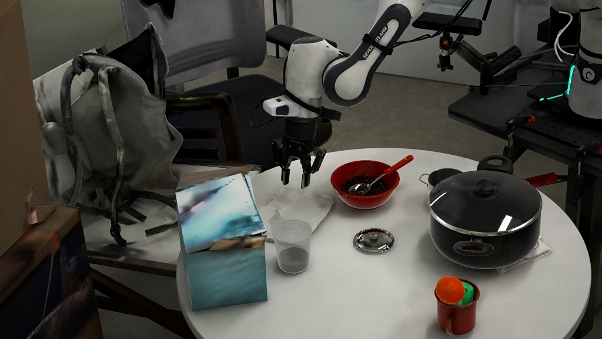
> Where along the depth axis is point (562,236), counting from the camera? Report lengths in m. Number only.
2.73
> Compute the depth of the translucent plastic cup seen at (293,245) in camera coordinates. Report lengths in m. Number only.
2.61
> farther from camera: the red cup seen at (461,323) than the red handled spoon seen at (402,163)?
No.
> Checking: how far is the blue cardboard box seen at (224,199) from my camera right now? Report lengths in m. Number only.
2.60
